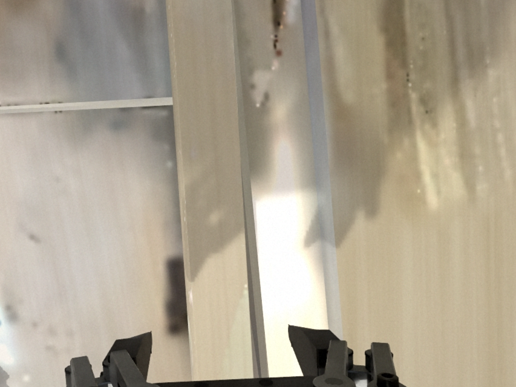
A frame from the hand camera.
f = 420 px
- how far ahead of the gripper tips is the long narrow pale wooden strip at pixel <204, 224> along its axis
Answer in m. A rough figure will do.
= 0.03
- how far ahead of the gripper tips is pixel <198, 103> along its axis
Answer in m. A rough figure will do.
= 0.03
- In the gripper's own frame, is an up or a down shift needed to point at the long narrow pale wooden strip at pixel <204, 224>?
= up
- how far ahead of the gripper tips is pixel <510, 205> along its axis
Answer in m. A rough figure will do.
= 0.08
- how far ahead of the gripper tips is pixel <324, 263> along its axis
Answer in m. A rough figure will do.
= 0.07
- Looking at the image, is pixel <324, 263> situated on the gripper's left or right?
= right
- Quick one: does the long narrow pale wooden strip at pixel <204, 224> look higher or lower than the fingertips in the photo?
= Higher
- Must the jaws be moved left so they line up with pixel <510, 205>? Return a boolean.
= False
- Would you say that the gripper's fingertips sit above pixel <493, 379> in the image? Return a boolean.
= True
